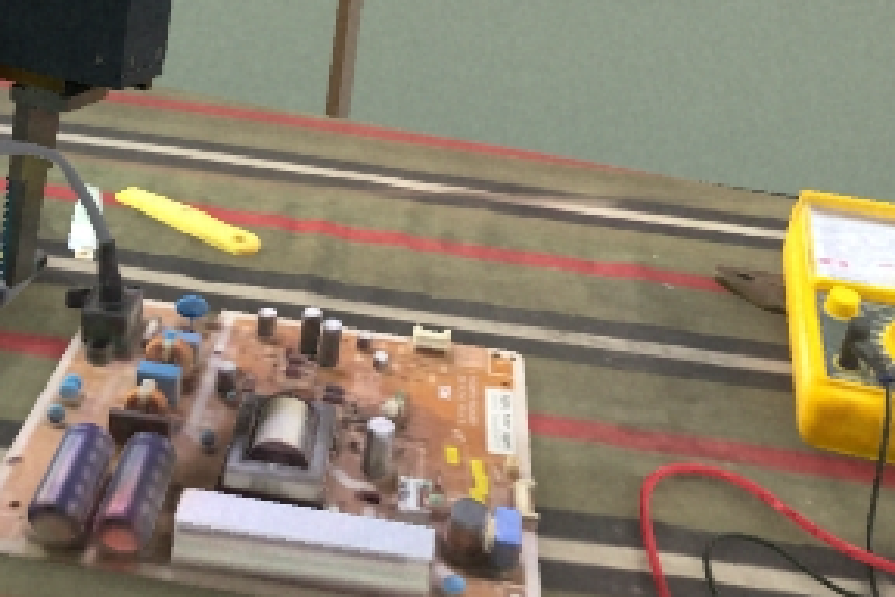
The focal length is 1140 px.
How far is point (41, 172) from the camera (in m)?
0.484
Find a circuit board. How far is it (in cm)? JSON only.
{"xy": [250, 505], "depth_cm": 38.2}
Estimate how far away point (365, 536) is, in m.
0.374
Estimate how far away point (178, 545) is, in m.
0.378
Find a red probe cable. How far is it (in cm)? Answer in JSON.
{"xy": [651, 480], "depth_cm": 44.4}
